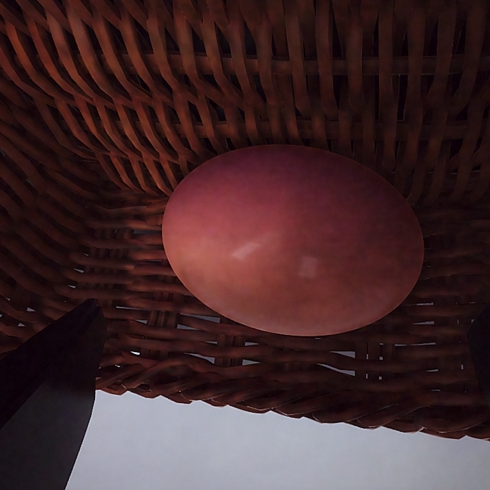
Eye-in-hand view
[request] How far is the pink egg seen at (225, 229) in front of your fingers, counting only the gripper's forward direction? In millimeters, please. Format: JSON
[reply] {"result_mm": 13}
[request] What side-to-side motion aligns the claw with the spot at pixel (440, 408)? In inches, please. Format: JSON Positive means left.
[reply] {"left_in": -1.7}
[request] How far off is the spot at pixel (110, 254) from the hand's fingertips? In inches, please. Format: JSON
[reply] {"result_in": 3.0}
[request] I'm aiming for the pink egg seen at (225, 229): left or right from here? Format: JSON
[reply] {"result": "left"}
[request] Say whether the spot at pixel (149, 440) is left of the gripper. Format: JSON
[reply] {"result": true}
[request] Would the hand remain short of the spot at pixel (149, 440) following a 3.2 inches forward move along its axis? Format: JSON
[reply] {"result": true}
